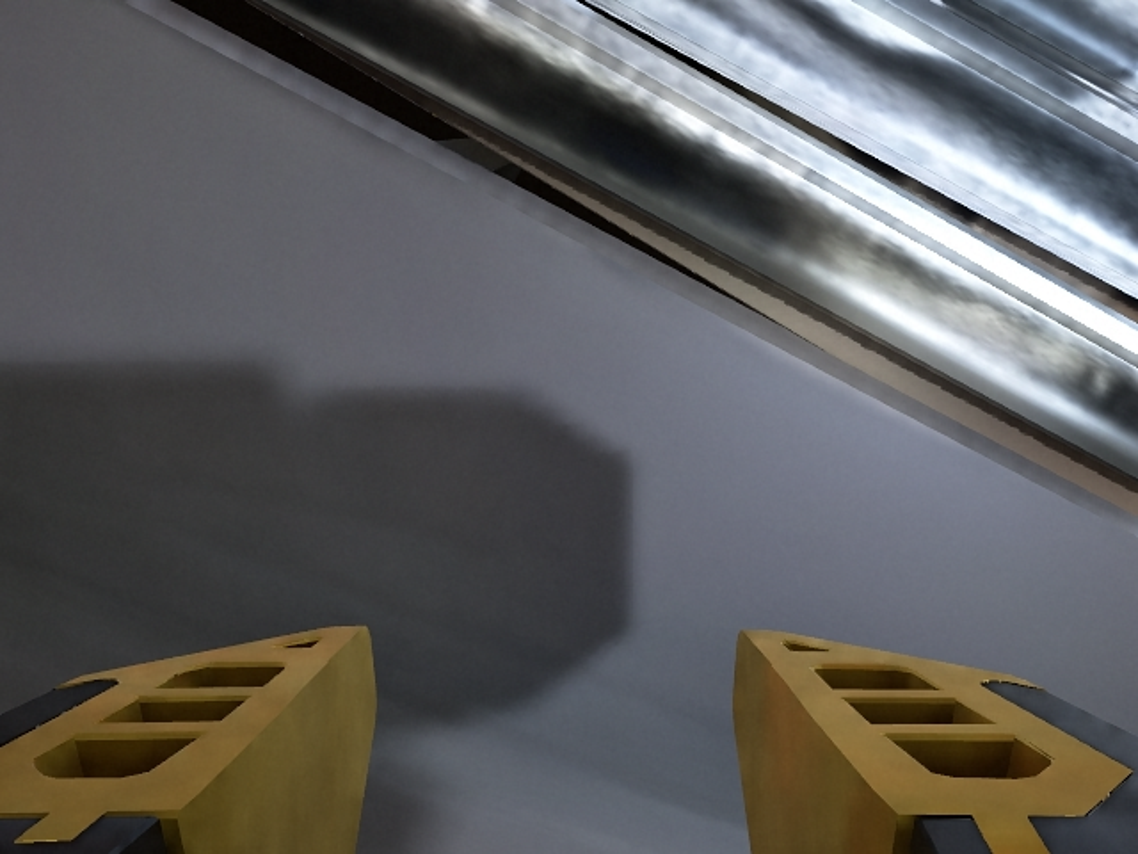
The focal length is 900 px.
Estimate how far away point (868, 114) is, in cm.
15.7
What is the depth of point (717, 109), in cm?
15.8
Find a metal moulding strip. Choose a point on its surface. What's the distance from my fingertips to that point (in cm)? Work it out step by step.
Where the fingertips would meet: pixel (553, 677), depth ≈ 12.3 cm
Metal moulding strip: pixel (827, 223), depth ≈ 16.5 cm
Forward = object depth - fingertip depth = 16.5 - 12.3 = 4.2 cm
Right of the fingertips ≈ 5.0 cm
Down from the fingertips ≈ -7.2 cm
Distance = √(forward² + right² + down²) = √(4.2² + 5.0² + (-7.2)²) = 9.7 cm
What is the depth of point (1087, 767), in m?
0.067
